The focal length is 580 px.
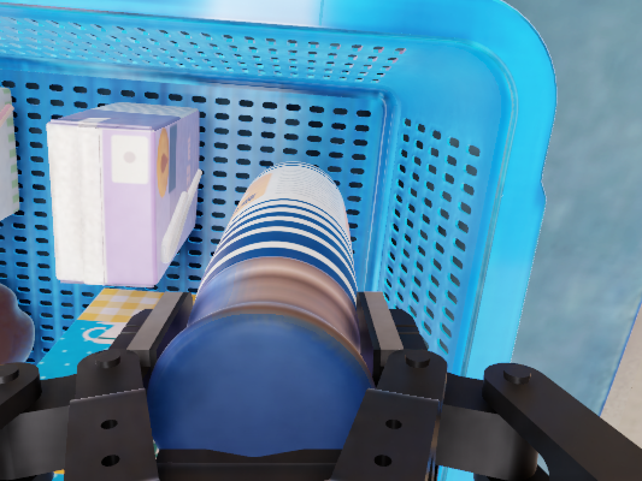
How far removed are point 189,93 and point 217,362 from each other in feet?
0.675

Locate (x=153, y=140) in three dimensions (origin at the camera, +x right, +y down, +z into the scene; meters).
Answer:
(-0.062, -0.037, 0.212)

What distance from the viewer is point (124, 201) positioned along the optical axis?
21.9 centimetres

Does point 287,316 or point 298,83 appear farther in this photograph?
point 298,83

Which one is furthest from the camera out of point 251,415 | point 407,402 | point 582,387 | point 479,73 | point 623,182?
point 582,387

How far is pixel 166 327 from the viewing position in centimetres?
13.4

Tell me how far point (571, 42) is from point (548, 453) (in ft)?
0.830

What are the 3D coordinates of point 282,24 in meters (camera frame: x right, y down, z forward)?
(-0.012, -0.070, 0.186)

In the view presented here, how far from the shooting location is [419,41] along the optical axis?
0.630 feet

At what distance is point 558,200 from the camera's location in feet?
1.041

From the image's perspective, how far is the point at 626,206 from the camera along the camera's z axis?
0.319m

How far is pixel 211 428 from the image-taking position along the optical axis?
12.1 centimetres

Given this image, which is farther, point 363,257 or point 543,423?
point 363,257

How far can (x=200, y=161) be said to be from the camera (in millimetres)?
302

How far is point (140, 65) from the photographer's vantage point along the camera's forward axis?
280mm

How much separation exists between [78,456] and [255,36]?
157 mm

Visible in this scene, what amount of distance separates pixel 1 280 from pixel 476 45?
0.911 feet
